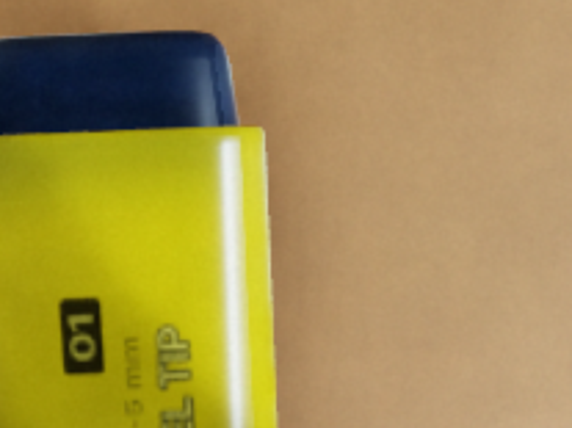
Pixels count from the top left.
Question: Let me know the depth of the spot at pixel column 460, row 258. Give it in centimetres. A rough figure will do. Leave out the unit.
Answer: 10

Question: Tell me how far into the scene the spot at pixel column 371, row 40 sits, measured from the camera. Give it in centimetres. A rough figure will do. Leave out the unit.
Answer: 10

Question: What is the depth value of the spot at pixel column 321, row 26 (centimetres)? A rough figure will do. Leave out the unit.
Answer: 10

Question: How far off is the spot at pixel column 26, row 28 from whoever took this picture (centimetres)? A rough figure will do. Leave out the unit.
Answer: 10

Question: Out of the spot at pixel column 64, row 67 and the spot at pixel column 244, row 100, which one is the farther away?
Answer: spot at pixel column 244, row 100

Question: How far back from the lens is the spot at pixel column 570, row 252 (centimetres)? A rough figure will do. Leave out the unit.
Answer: 10

